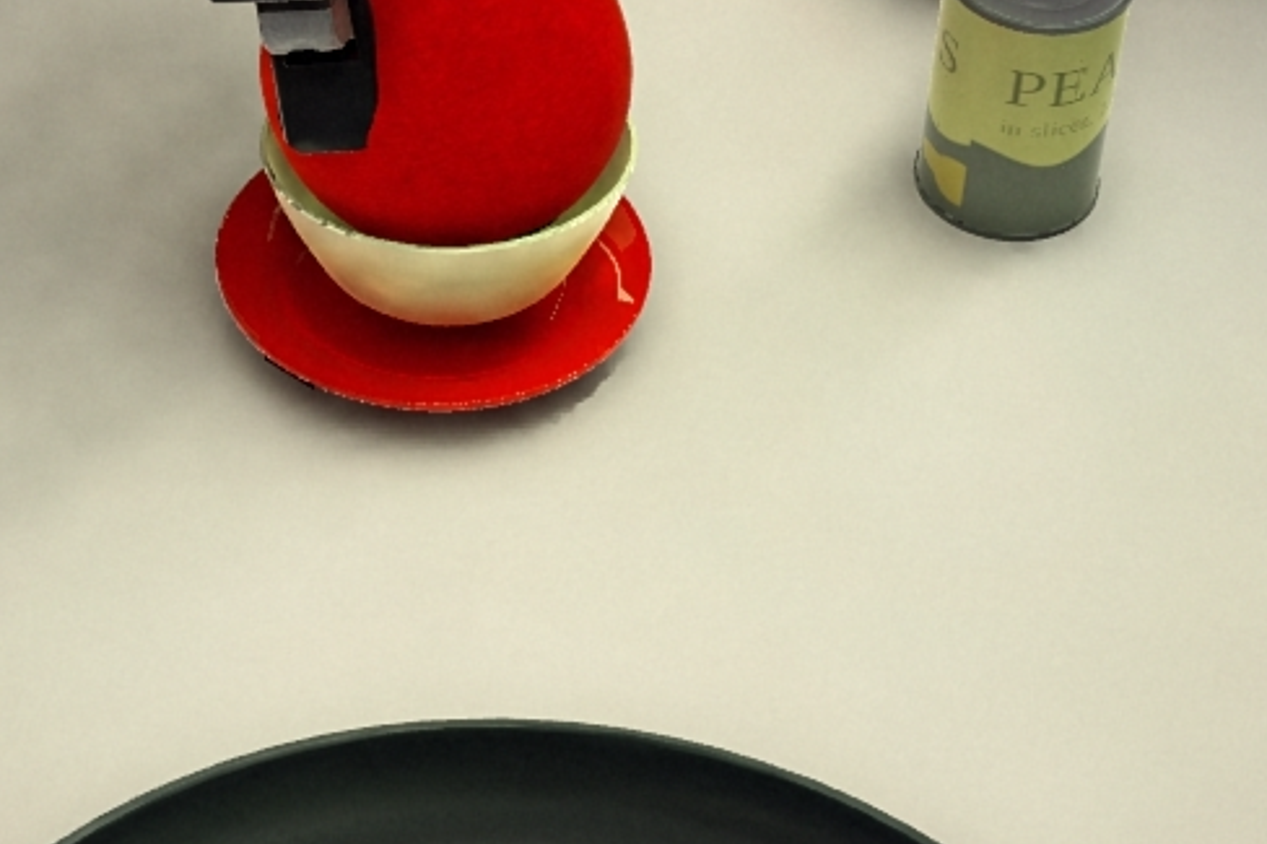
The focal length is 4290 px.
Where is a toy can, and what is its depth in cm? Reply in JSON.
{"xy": [1050, 81], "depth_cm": 95.0}
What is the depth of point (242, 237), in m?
0.954
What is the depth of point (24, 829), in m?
0.843
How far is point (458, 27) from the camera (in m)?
0.883
